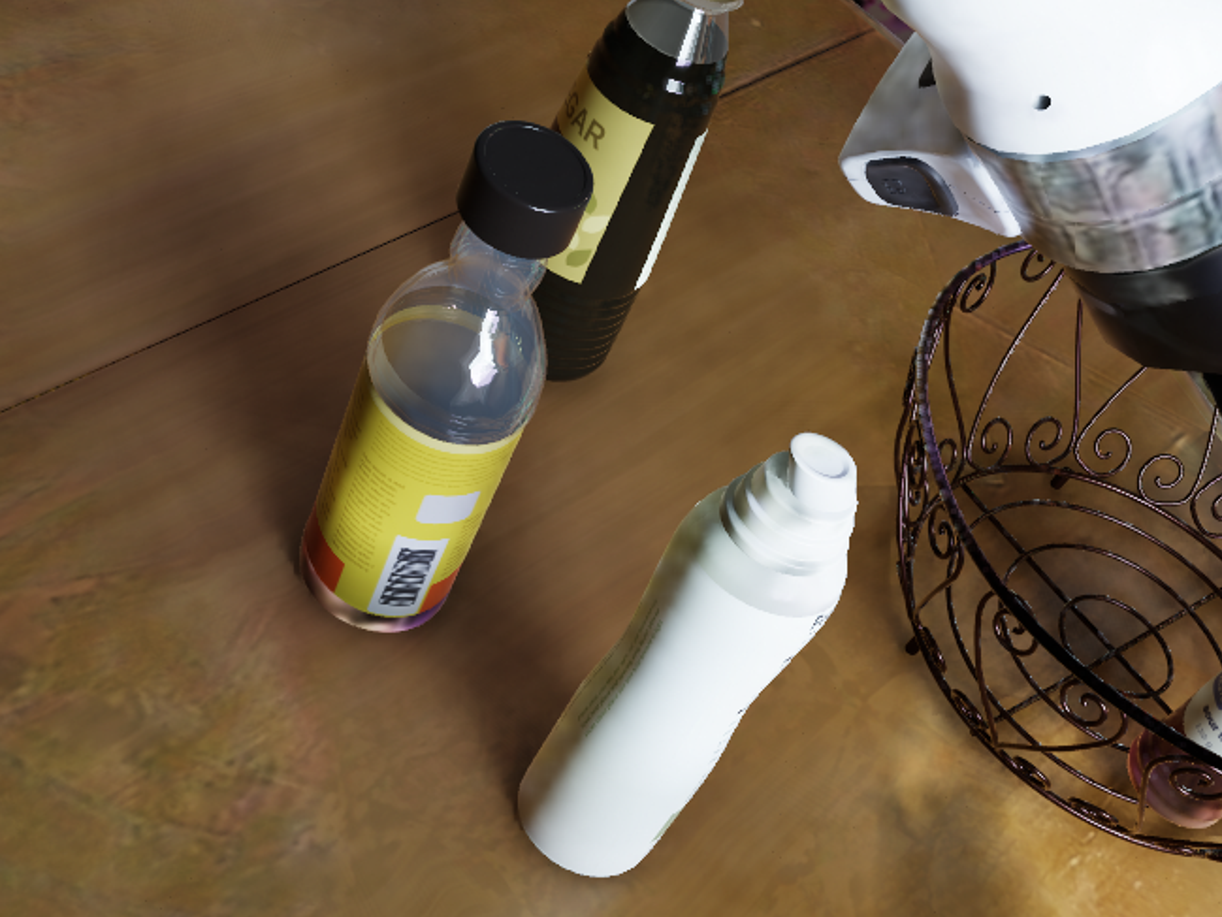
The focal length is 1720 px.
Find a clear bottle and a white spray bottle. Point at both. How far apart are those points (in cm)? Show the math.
Clear bottle: at (454, 439), depth ≈ 57.2 cm
White spray bottle: at (708, 627), depth ≈ 50.8 cm
Gap across the image ≈ 9.9 cm
Depth gap = 57.2 − 50.8 = 6.4 cm
Distance = √(gap across the image² + depth gap²) = √(9.9² + 6.4²) = 11.8 cm
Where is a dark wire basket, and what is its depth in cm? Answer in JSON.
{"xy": [938, 319], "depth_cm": 71.1}
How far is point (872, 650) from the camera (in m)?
0.73
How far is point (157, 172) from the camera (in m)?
0.77
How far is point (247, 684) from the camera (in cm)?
62.8
